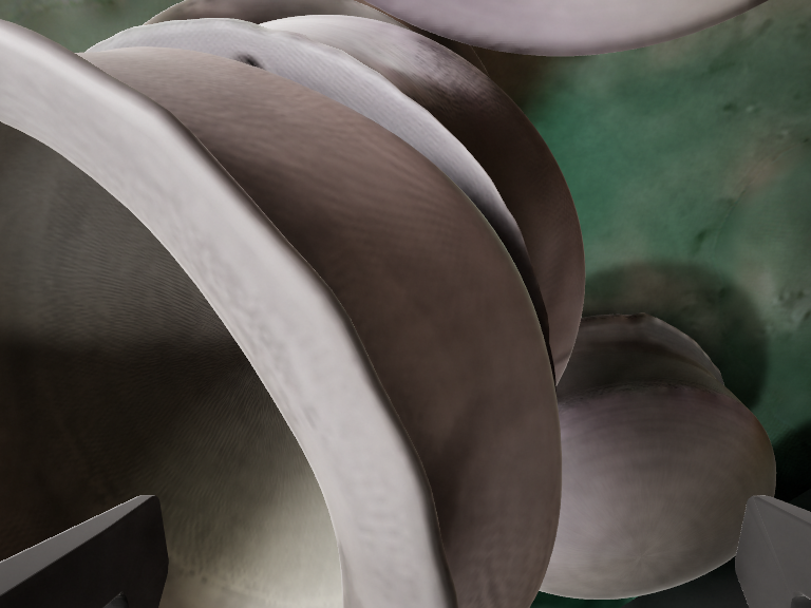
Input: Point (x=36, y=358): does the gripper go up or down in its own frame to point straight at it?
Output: Down
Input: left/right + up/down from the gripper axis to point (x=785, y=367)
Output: Right: 25.1 cm, down: 13.0 cm
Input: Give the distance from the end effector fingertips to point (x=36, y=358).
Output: About 16.5 cm
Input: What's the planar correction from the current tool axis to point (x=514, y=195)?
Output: Right: 2.6 cm, up: 3.0 cm
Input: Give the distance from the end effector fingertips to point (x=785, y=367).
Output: About 43.4 cm
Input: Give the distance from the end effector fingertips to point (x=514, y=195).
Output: About 12.2 cm
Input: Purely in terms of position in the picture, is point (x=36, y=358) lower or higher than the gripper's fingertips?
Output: Higher
